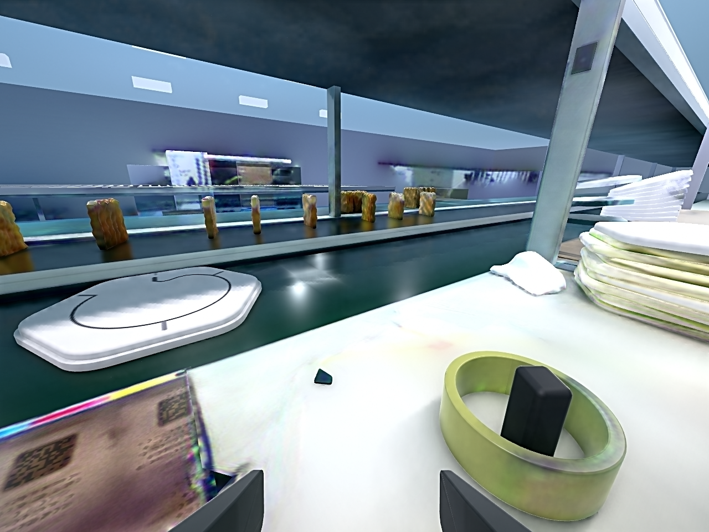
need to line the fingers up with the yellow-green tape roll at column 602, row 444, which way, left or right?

right

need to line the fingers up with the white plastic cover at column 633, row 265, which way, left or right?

right

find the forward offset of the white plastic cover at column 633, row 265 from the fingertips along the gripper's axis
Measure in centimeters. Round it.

26 cm

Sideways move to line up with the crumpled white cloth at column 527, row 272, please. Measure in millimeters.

272 mm to the right

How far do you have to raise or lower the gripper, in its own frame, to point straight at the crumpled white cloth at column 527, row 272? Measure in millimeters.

39 mm up

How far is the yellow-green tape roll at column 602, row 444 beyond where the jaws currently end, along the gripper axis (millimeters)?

69 mm

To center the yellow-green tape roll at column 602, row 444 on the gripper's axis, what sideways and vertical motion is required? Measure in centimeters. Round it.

13 cm to the right, 4 cm down

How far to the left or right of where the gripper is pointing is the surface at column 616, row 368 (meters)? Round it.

0.23 m to the right

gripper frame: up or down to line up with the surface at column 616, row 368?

down

